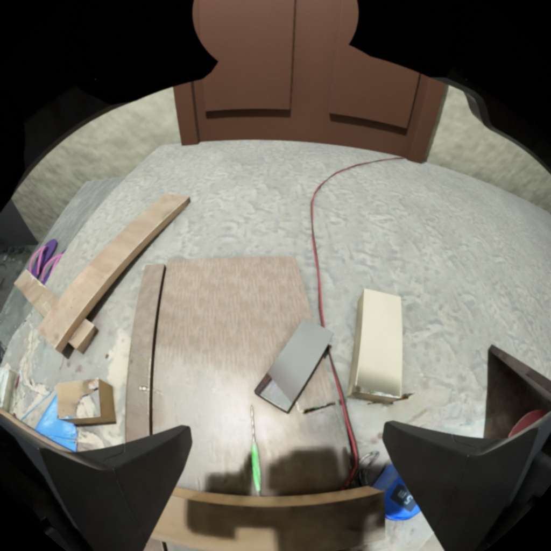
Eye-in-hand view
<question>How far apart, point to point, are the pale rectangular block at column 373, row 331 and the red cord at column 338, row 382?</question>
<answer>7.8cm</answer>
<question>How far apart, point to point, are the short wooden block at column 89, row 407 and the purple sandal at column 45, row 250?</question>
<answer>82.1cm</answer>
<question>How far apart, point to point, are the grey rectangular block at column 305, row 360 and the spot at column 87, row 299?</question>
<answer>34.4cm</answer>
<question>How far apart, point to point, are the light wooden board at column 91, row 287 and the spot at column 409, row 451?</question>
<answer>44.2cm</answer>
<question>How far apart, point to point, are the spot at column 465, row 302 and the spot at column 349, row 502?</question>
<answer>39.8cm</answer>
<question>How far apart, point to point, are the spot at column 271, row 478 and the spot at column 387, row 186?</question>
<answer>70.6cm</answer>
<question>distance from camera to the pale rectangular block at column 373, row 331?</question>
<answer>28.2cm</answer>
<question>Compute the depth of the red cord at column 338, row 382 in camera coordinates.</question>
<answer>27.1cm</answer>
